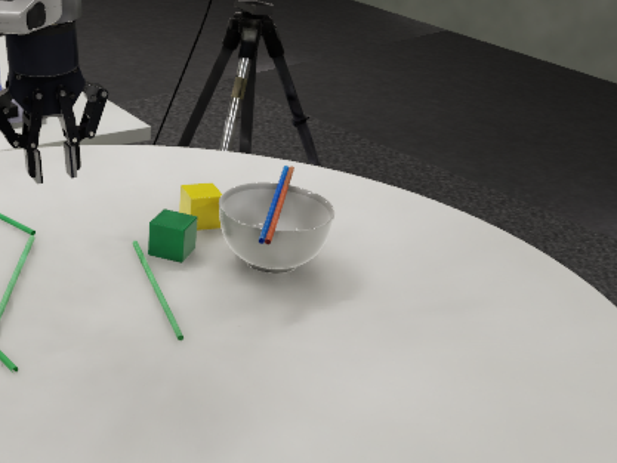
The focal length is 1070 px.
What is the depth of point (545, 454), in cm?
113.2
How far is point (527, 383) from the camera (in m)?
1.251
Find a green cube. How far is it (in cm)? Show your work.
Position in the image: (179, 244)
Endpoints: (167, 258), (177, 211)
Apparent size = √((177 − 167)² + (258 − 211)²) = 48 px
Actual size ≈ 6.6 cm
Distance = focal length × actual size ÷ apparent size = 1070 × 6.6 ÷ 48 = 147.1 cm
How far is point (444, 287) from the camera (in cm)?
144.0
